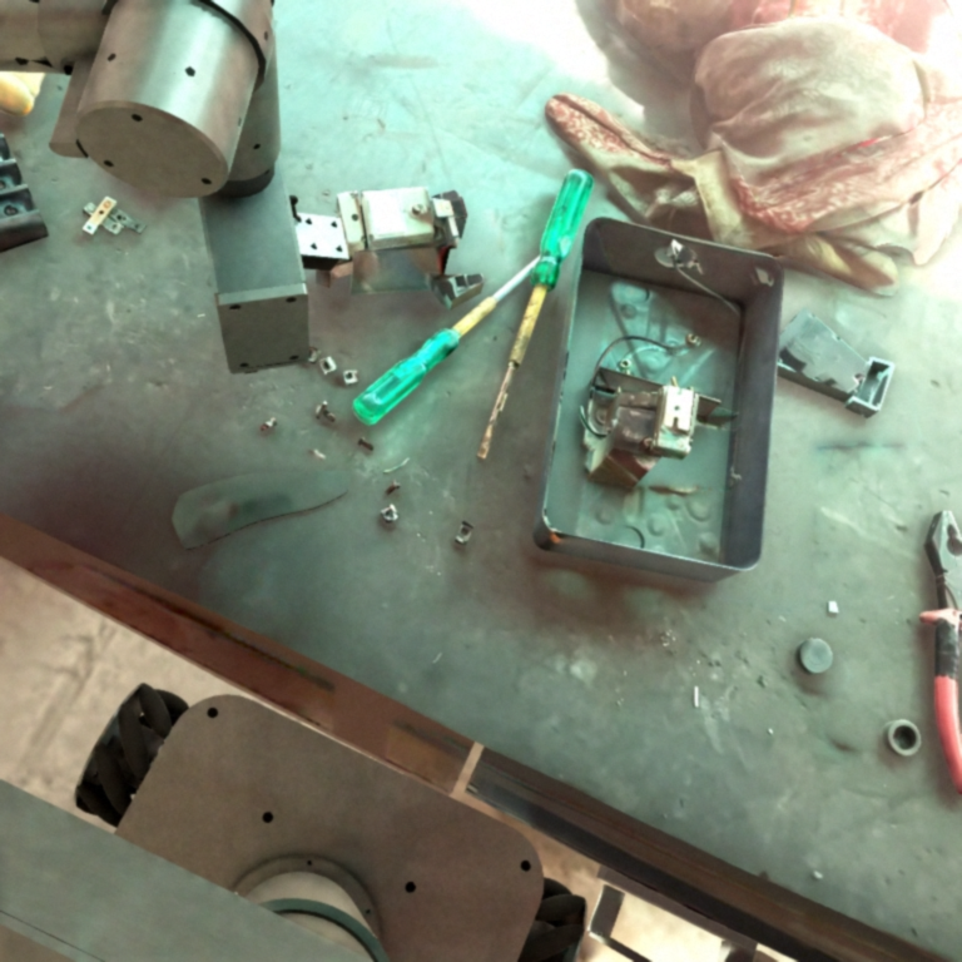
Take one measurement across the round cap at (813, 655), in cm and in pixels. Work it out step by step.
Real size: about 2.4 cm
Edge pixels: (794, 662), (830, 650)
Size in pixels = sqrt((830 - 794)^2 + (662 - 650)^2) = 38 px
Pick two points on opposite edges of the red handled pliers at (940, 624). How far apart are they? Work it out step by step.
Real size: about 15.5 cm
Edge pixels: (940, 512), (940, 742)
Size in pixels = 742 - 512 = 230 px
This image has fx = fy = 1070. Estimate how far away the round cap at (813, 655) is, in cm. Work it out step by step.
Depth = focal length * real size / size in pixels = 1070 * 2.4 / 38 = 67.6 cm
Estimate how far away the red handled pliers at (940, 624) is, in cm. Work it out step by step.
Depth = focal length * real size / size in pixels = 1070 * 15.5 / 230 = 72.1 cm
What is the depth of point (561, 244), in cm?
74.9
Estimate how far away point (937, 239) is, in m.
0.795
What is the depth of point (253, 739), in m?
1.288
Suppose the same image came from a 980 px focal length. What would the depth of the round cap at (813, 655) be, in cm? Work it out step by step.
Depth = focal length * real size / size in pixels = 980 * 2.4 / 38 = 61.9 cm
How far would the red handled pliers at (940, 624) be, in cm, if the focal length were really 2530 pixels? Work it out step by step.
Depth = focal length * real size / size in pixels = 2530 * 15.5 / 230 = 170.5 cm
